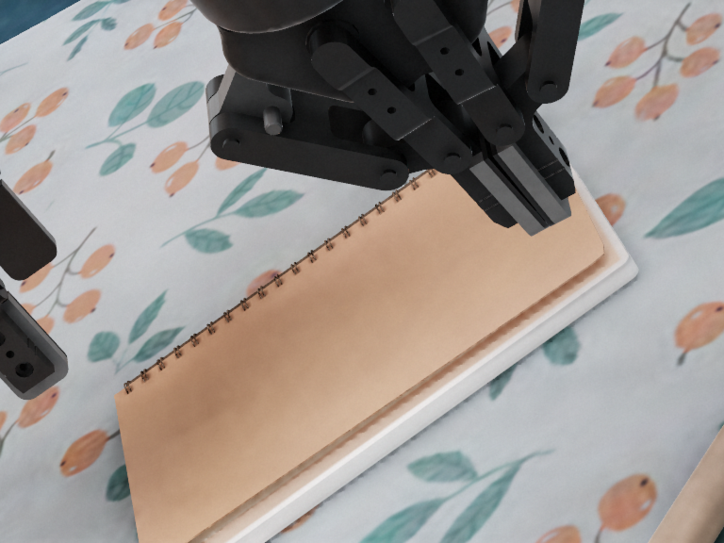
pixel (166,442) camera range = 98 cm
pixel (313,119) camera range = 72 cm
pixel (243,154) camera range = 71 cm
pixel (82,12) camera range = 141 cm
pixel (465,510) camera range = 85 cm
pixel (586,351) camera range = 88 cm
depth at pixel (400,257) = 98 cm
